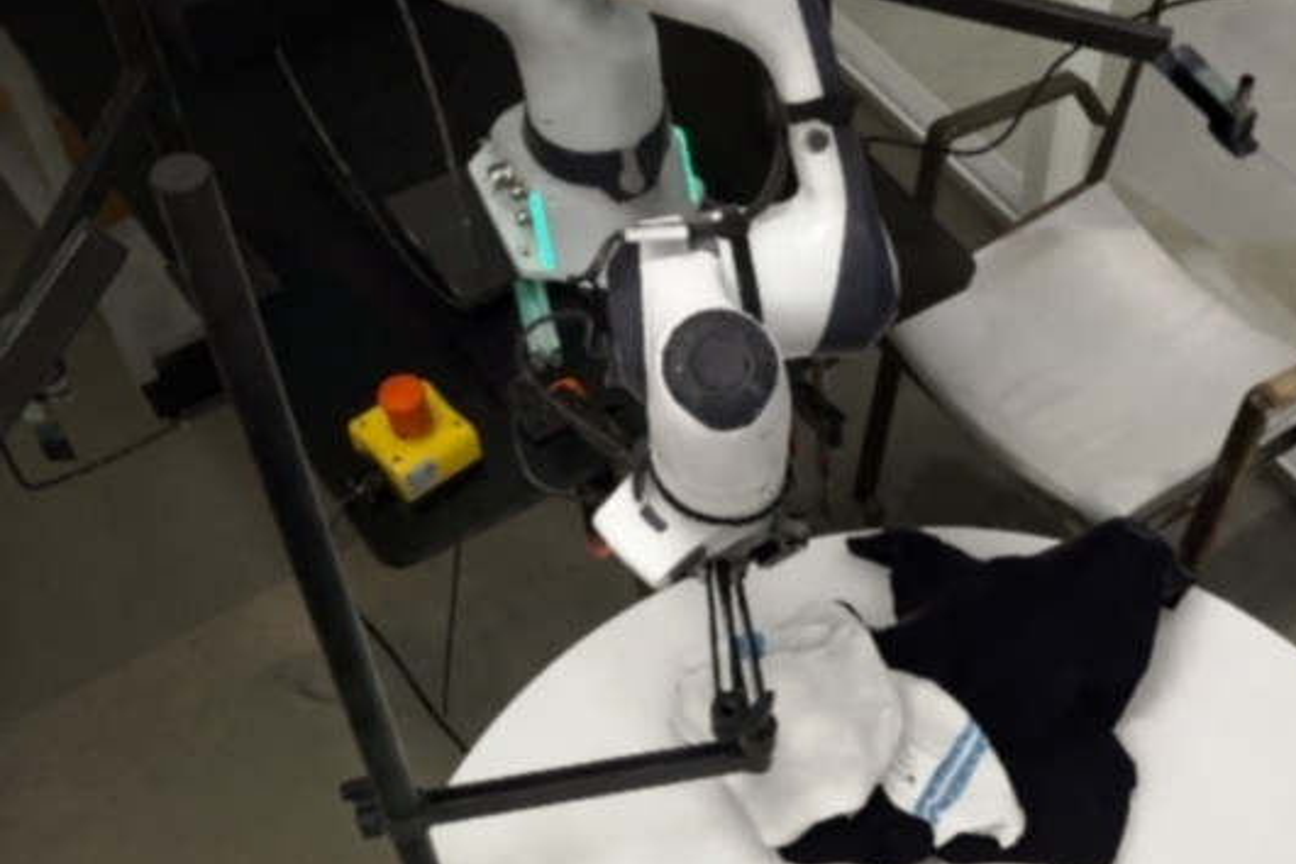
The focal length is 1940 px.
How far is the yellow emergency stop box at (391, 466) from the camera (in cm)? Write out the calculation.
Physical span ~ 10.8 cm
Endpoints: (351, 492), (465, 419)
Span in the image = sqrt((465 - 351)**2 + (492 - 419)**2) = 135 px
Depth = focal length * physical span / span in the image = 1940 * 10.8 / 135 = 155.2 cm
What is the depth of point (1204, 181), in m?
2.35
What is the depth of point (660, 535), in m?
1.24
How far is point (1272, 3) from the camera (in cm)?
216.4
